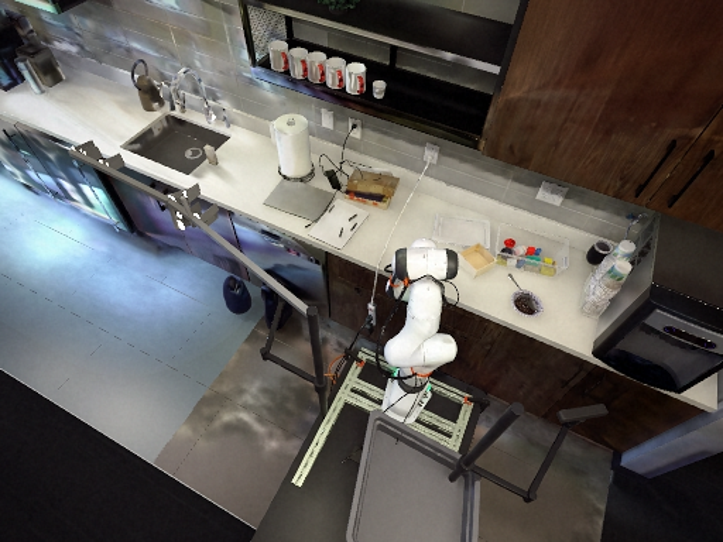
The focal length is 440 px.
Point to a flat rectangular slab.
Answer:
[311,208]

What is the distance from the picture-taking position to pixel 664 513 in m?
2.296

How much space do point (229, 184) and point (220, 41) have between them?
29.43 inches

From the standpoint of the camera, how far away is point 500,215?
7.529 feet

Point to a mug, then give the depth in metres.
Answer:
(280, 51), 1.852 metres

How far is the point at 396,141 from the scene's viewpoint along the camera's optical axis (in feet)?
7.491

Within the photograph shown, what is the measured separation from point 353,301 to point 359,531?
1229mm

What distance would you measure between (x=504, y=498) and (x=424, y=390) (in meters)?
1.073

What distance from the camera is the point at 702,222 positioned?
4.911 feet

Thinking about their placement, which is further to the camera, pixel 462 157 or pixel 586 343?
pixel 462 157

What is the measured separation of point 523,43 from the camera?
134.5cm

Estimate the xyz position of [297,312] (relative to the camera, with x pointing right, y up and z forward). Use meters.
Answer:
(-0.433, -0.281, 2.950)

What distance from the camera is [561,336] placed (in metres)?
1.924

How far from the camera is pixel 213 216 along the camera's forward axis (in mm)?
1561

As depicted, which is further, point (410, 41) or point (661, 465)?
point (661, 465)

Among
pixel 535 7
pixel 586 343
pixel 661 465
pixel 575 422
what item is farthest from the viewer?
pixel 661 465

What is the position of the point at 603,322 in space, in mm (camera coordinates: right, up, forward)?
(1044, -222, 1887)

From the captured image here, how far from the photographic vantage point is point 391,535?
1.500m

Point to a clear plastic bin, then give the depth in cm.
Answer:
(528, 236), 215.7 cm

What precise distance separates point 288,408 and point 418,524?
3.998 feet
